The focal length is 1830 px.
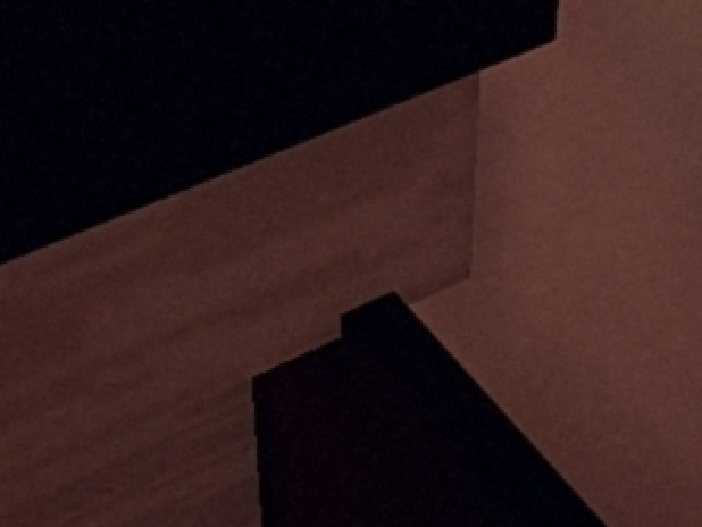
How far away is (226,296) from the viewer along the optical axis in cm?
27.1

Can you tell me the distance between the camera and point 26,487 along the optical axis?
0.323 metres

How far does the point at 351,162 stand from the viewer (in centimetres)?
26.8

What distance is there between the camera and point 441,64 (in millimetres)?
211

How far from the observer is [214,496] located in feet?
1.166

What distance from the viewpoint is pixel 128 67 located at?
0.607 feet

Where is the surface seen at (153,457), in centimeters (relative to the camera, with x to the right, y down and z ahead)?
(-3.6, 3.6, 33.8)

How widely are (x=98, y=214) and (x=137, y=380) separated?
7.9 centimetres

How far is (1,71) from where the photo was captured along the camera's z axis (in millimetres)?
176

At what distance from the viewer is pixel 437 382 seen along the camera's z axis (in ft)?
0.914

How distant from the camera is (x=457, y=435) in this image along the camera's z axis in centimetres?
27.1

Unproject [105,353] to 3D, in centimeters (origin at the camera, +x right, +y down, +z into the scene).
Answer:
(-3.5, 1.3, 26.4)

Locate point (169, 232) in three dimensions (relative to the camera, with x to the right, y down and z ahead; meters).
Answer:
(-0.026, -0.004, 0.256)
